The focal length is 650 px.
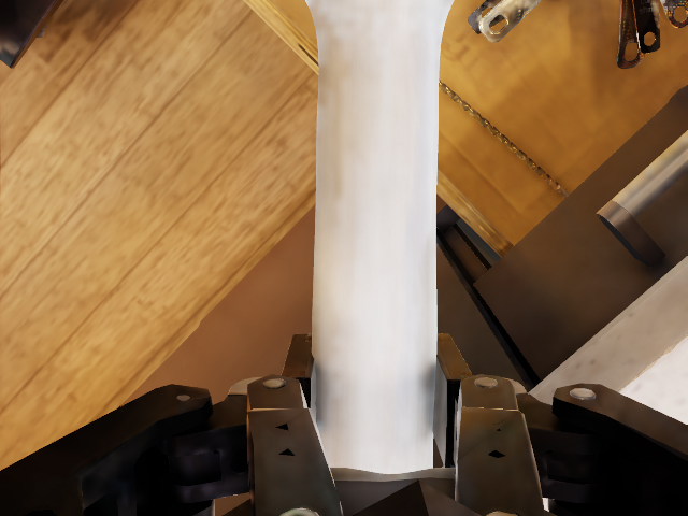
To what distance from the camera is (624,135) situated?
514mm

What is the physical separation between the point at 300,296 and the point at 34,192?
64.1 centimetres

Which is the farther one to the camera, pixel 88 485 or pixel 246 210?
pixel 246 210

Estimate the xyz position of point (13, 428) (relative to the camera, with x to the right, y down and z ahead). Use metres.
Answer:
(-0.636, 0.328, 1.246)

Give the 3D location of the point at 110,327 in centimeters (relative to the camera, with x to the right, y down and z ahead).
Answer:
(-43.0, 12.8, 119.1)

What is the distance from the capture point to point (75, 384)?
122.4 centimetres

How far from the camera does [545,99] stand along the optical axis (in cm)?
50.2

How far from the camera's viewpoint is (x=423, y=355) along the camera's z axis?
0.15 metres

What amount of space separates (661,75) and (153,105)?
2.658 ft

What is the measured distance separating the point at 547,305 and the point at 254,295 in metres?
0.61

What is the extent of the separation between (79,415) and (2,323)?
22.6 cm

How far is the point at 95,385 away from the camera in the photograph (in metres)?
1.23

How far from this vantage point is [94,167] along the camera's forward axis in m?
1.10

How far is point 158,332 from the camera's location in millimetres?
1199

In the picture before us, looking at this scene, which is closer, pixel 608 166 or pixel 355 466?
pixel 355 466

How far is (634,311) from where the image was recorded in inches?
9.99

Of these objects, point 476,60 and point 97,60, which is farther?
point 97,60
